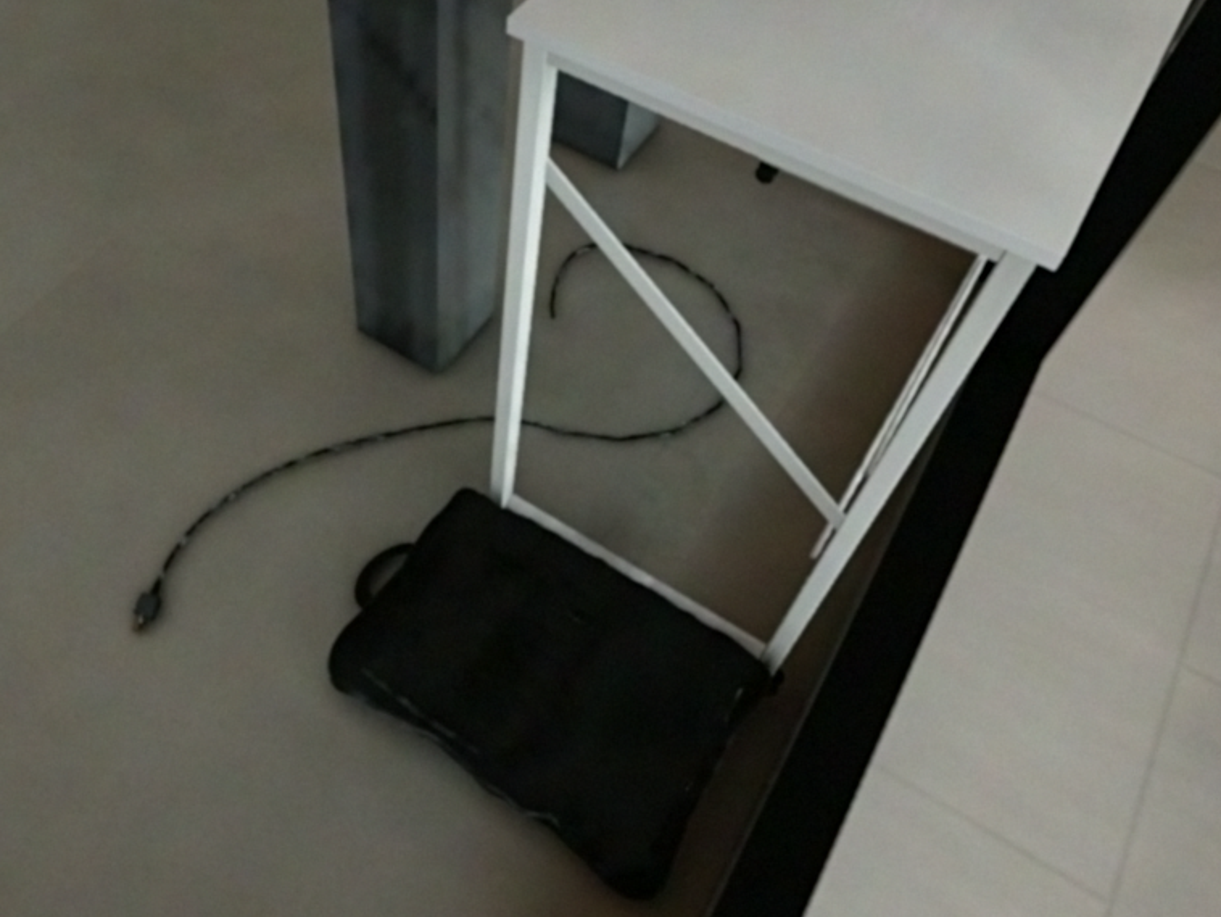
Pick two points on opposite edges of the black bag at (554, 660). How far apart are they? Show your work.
Real size ≈ 28.4 cm
Opposite edges: (479, 784), (612, 565)
Size in the image = √((612 - 479)² + (784 - 565)²) = 256 px
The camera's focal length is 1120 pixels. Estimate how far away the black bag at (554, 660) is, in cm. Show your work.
Distance = focal length × real size / size in the image = 1120 × 28.4 / 256 = 124.2 cm
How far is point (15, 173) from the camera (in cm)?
178.0
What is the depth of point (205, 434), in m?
1.487
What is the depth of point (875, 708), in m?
1.151
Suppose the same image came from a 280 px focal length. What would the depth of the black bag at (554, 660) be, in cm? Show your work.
Distance = focal length × real size / size in the image = 280 × 28.4 / 256 = 31.1 cm
